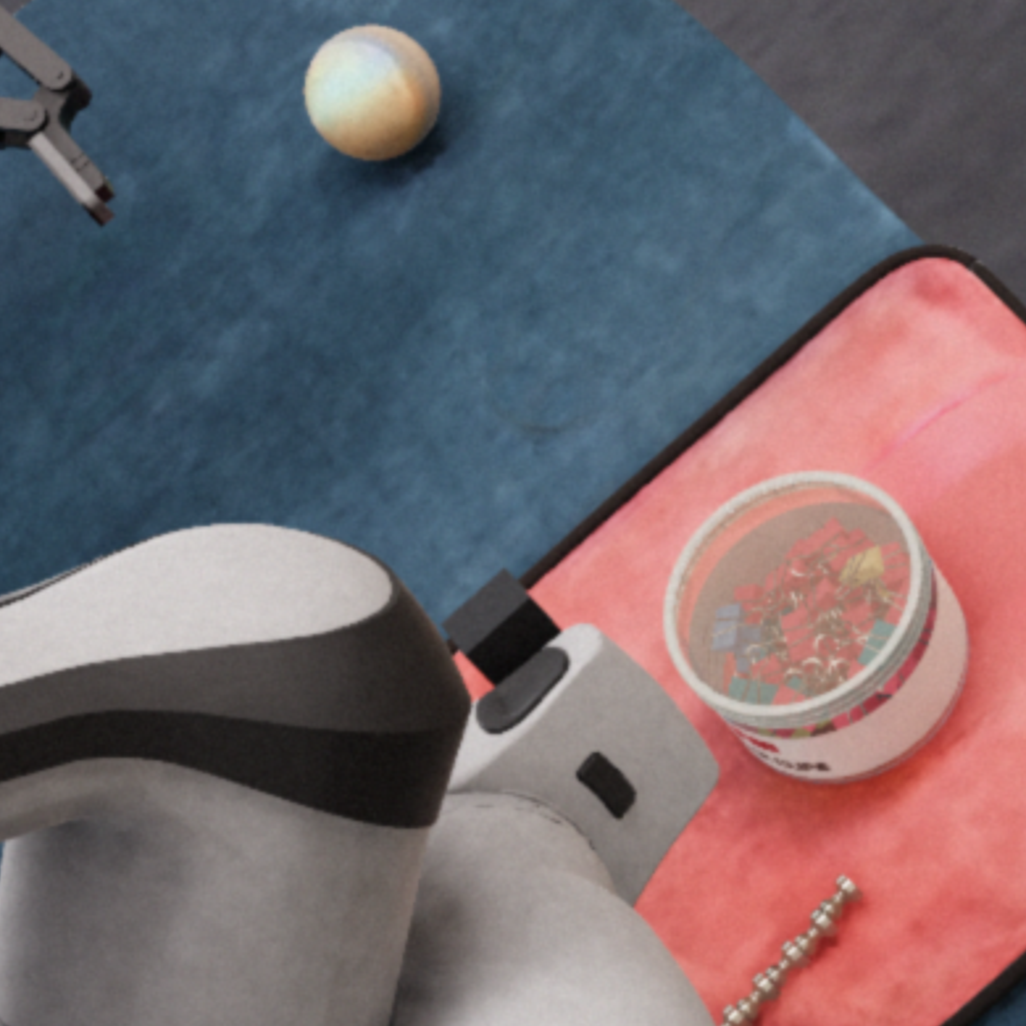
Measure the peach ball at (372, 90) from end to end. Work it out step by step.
Actual size ≈ 6.4 cm
Edge pixels: (372, 26), (372, 159)
Size in pixels = 159 - 26 = 133 px
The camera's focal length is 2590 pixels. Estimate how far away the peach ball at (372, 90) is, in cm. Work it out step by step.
Distance = focal length × actual size / size in pixels = 2590 × 6.4 / 133 = 124.6 cm
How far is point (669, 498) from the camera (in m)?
1.121
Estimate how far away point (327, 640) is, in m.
0.574
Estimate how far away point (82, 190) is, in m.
0.983
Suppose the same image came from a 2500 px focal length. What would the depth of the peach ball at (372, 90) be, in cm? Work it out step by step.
Distance = focal length × actual size / size in pixels = 2500 × 6.4 / 133 = 120.3 cm
